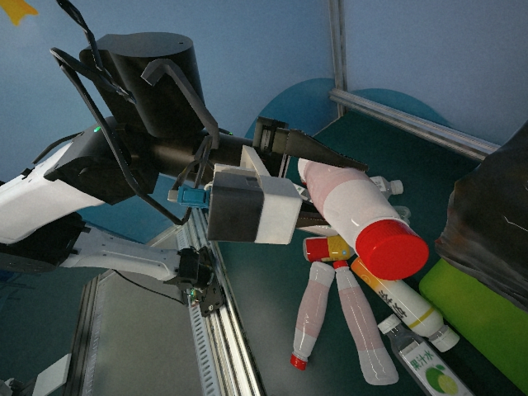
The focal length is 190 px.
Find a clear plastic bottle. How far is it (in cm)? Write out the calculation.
Location: (409, 350)
Edges: (414, 379), (439, 355)
Size in the image = √((439 - 414)² + (379 - 355)²) = 35 px
True size ≈ 5.5 cm
Distance from the camera = focal length × true size / size in the image = 190 × 5.5 / 35 = 29.9 cm
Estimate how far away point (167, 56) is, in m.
0.12
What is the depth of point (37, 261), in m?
0.27
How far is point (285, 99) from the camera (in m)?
0.66
